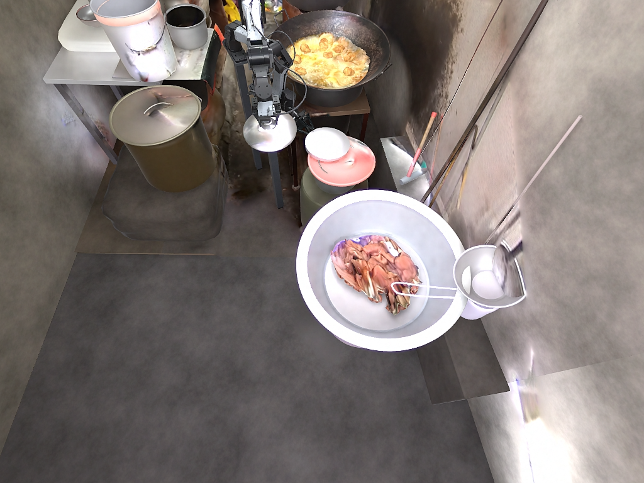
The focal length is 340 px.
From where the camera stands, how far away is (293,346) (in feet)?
6.42

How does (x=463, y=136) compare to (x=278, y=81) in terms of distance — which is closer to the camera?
(x=463, y=136)

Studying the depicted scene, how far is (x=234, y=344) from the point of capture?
1.95 metres

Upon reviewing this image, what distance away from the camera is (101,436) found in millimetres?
1720

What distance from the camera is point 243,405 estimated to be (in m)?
1.80

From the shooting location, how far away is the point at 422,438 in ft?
5.77

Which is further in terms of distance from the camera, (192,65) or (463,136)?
(192,65)

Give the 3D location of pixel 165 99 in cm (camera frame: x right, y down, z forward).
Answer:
(-81.9, -74.3, 178.4)

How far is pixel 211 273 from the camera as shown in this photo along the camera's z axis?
2155mm

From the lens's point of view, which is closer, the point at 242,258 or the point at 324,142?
the point at 324,142

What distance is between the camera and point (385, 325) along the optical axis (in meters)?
1.53

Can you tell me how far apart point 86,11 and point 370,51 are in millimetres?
1650

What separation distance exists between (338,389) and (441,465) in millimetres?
617

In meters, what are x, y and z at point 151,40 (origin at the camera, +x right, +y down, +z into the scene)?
(-0.845, -0.994, 1.691)

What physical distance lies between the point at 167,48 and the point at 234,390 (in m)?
1.84

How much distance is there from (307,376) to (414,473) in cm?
69.6

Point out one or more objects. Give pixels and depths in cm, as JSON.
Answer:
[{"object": "light grey container", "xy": [488, 297], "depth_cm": 139.8}, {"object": "dark metal wok", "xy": [366, 61], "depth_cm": 194.5}, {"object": "white container", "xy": [148, 44], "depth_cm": 169.5}, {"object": "lidded stockpot", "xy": [168, 114], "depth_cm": 172.7}]

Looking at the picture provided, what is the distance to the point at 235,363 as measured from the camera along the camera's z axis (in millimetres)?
1904
